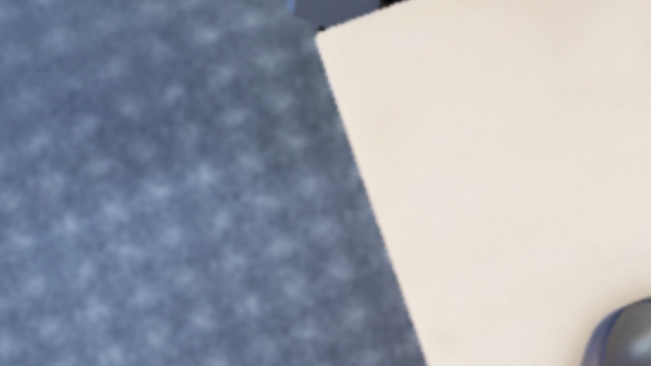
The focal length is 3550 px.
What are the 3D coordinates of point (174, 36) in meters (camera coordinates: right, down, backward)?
(-0.085, -0.082, -1.992)

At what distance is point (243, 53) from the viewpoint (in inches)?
78.26

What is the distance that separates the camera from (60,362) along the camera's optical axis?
77.57 inches

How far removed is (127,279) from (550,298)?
80.0 cm

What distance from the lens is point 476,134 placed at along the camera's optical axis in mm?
1206

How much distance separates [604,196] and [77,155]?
819mm

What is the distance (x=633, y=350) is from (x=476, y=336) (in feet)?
0.197

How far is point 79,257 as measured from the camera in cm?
197.8

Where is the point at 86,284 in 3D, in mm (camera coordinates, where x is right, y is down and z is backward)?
(-133, 56, -1975)

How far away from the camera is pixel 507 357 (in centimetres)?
119.5

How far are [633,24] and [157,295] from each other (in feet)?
2.619

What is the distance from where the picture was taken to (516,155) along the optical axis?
47.40 inches

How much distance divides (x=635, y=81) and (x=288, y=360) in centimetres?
78.0

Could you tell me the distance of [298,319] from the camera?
1966 mm

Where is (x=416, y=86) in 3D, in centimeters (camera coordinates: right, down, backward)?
(3.1, -3.3, -120.9)

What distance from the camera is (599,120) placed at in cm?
120.4

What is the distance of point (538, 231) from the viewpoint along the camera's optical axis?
1200 millimetres

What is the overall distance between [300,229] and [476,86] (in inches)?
30.29
